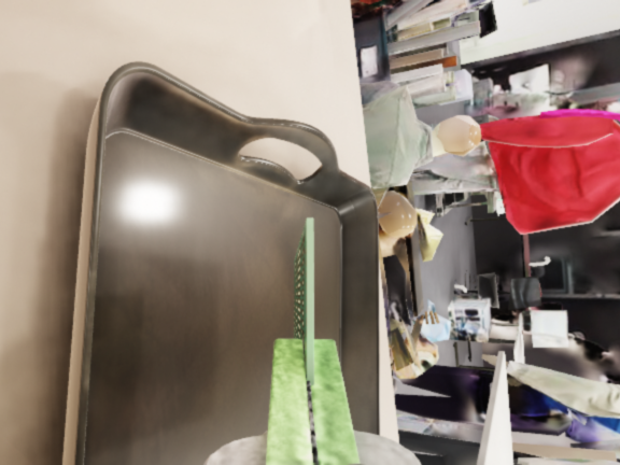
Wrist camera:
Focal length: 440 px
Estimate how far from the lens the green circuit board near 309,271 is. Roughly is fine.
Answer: ~9 centimeters.
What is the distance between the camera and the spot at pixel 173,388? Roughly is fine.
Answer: ~21 centimeters.
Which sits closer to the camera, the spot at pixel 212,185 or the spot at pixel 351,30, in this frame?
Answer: The spot at pixel 212,185.
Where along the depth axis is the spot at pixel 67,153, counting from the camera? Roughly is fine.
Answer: ~17 centimeters.
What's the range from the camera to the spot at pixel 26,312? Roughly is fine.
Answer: ~15 centimeters.
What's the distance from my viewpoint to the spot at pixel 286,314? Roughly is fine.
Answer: ~31 centimeters.
